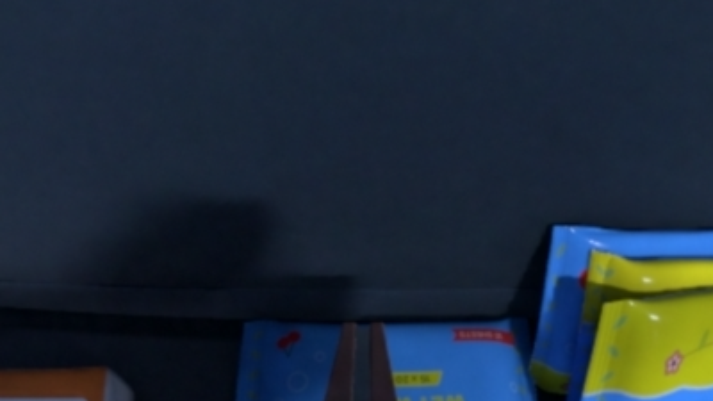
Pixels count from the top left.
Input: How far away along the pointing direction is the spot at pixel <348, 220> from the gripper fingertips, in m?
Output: 0.028 meters.
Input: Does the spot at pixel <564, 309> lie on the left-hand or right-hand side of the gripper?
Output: Right.
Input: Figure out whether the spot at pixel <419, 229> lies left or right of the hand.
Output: Right.
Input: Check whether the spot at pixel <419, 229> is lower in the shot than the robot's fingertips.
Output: No.
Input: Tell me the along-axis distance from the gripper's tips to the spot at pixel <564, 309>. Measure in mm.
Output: 28 millimeters.
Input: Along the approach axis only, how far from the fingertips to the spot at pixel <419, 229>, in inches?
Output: 1.2 inches.
